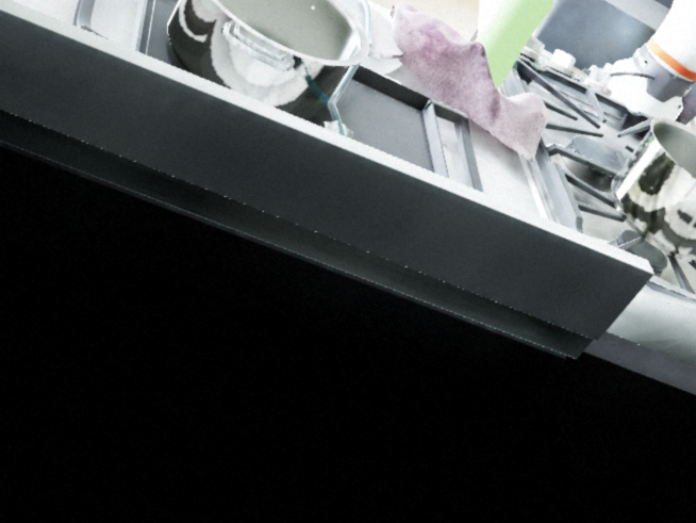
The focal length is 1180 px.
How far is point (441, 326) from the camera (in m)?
1.267
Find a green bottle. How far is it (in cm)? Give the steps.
Location: (525, 1)
Endpoints: (499, 5), (536, 29)
Apparent size = √((536 - 499)² + (29 - 5)²) = 44 px
Real size ≈ 6.0 cm
Distance from the camera = focal length × real size / apparent size = 1180 × 6.0 / 44 = 160.9 cm
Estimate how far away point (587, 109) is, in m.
1.818
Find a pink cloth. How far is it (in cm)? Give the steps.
Location: (519, 119)
Endpoints: (392, 25), (544, 128)
Apparent size = √((544 - 392)² + (128 - 25)²) = 184 px
Real size ≈ 23.9 cm
Distance from the camera = focal length × real size / apparent size = 1180 × 23.9 / 184 = 153.3 cm
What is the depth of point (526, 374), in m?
1.321
